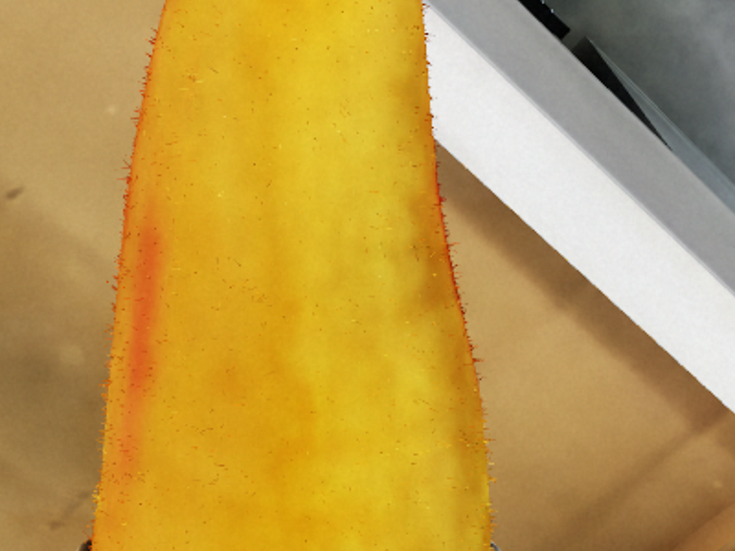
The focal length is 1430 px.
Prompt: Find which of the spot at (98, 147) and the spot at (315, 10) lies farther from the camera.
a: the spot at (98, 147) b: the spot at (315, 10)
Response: a

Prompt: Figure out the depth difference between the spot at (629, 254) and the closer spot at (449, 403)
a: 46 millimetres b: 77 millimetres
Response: b

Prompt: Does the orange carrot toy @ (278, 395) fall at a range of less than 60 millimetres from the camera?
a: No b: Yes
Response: a

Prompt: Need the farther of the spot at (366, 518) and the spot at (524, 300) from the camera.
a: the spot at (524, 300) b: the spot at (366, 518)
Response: a

